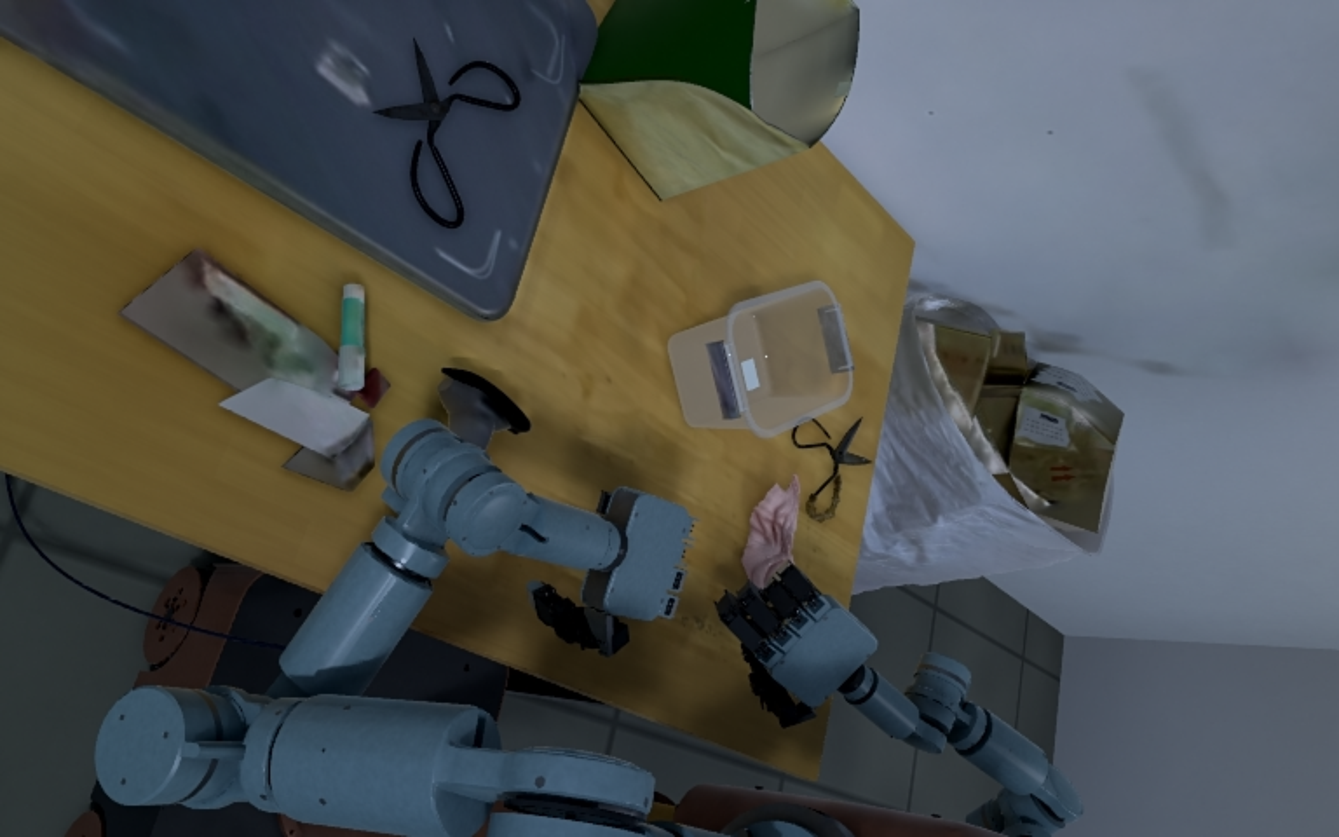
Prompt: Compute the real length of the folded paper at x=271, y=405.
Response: 0.11 m

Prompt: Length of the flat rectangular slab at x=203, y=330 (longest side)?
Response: 0.18 m

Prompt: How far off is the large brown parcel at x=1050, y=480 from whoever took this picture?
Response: 1.82 m

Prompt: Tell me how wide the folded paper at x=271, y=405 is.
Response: 0.05 m

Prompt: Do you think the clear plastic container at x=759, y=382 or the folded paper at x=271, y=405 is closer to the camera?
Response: the folded paper

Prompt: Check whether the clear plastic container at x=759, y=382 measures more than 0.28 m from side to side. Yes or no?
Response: no

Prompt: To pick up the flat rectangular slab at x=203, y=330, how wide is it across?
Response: 0.09 m

